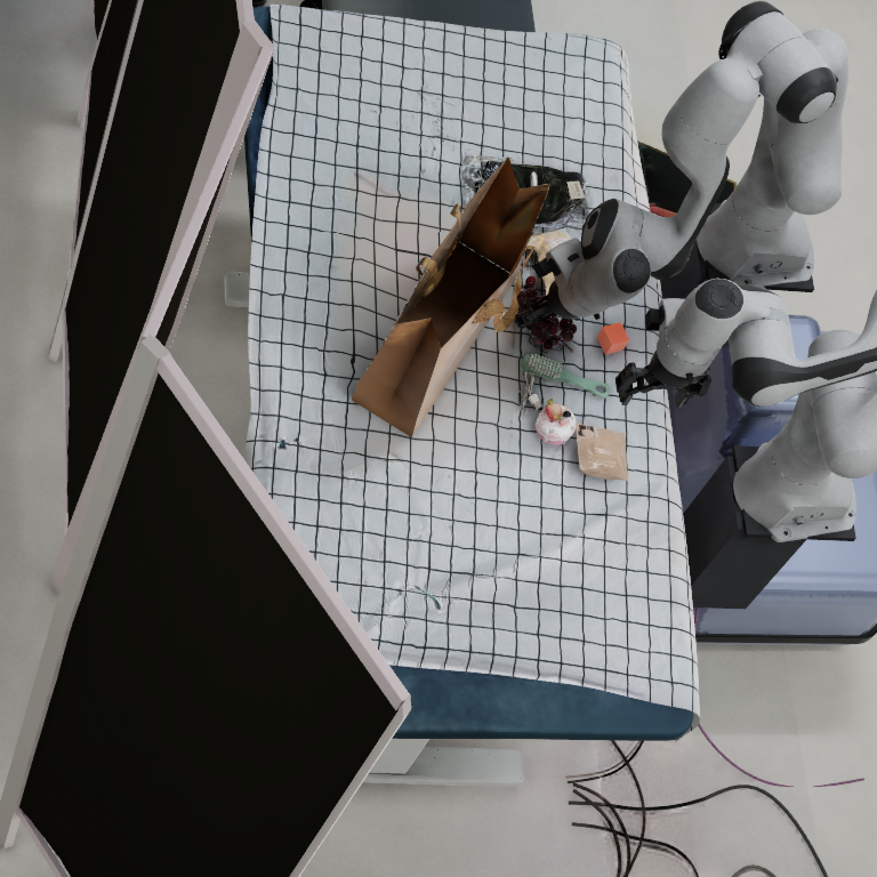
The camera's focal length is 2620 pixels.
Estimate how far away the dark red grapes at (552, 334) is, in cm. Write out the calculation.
Real span ≈ 7.5 cm
Endpoints: (531, 334), (574, 334)
Span in the image = 574 - 531 = 43 px
Depth = focal length · real span / span in the image = 2620 · 7.5 / 43 = 457.0 cm
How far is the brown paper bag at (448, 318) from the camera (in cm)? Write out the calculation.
Real span ≈ 46.4 cm
Endpoints: (385, 421), (532, 186)
Span in the image = √((532 - 385)² + (421 - 186)²) = 277 px
Depth = focal length · real span / span in the image = 2620 · 46.4 / 277 = 438.9 cm
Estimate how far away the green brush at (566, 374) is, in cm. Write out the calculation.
Real span ≈ 16.2 cm
Endpoints: (522, 360), (609, 389)
Span in the image = √((609 - 522)² + (389 - 360)²) = 92 px
Depth = focal length · real span / span in the image = 2620 · 16.2 / 92 = 461.3 cm
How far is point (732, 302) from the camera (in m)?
3.921
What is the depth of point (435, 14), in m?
5.150
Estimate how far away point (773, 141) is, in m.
4.472
